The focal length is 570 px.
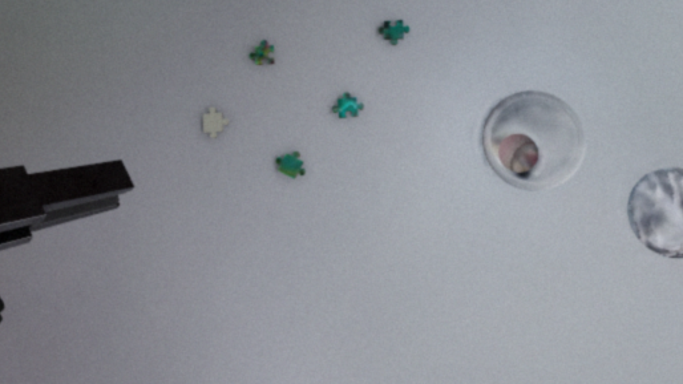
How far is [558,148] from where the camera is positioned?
369 mm

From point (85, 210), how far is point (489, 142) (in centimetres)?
24.5

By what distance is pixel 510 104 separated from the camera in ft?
1.231

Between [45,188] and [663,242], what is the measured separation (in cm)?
35.7

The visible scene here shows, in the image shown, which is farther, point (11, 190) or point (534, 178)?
point (534, 178)

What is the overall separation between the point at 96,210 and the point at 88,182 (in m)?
0.022

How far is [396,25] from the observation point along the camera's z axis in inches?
15.32

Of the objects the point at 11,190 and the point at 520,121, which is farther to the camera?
the point at 520,121

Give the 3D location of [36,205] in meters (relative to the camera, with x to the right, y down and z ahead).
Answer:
(-0.126, 0.005, 0.238)

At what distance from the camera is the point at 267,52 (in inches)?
15.49

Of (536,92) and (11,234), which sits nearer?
(11,234)

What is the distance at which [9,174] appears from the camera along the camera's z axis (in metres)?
0.237

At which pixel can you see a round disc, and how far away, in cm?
(529, 149), 38.0 cm

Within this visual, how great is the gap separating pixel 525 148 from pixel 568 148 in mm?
27

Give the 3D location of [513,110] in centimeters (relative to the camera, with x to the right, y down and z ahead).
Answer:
(11.5, -5.4, 37.4)

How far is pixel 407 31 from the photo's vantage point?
0.388m

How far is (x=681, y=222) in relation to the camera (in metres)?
0.363

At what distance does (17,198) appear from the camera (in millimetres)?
234
